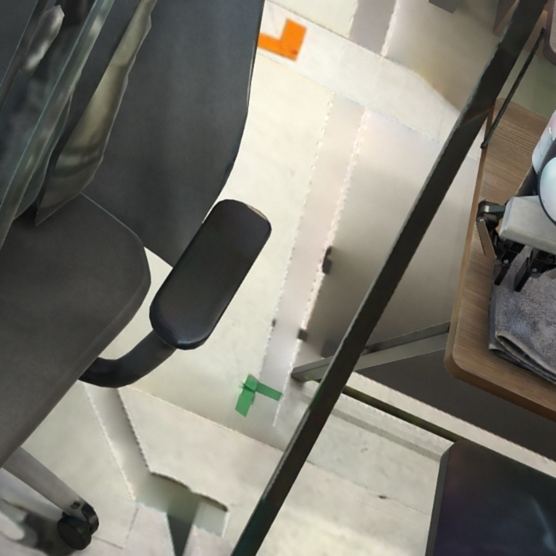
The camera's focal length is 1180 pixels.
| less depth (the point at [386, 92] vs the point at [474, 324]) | point at [474, 324] |
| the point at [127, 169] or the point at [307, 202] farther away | point at [307, 202] |
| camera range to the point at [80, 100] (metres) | 1.48 |
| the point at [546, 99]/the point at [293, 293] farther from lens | point at [546, 99] |
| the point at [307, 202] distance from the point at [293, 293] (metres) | 0.23 |
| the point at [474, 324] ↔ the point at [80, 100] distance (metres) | 0.57 |
